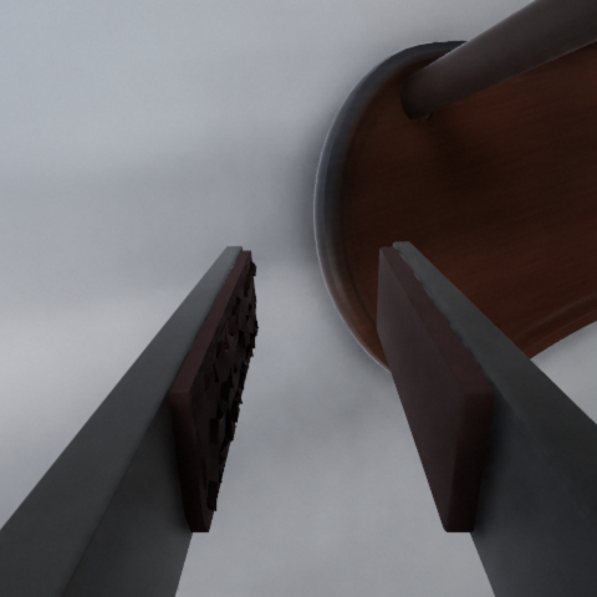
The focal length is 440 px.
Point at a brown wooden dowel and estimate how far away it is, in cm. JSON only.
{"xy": [439, 82], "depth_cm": 14.0}
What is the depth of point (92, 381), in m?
0.153
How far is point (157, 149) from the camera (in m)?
0.150
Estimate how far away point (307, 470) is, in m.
0.184
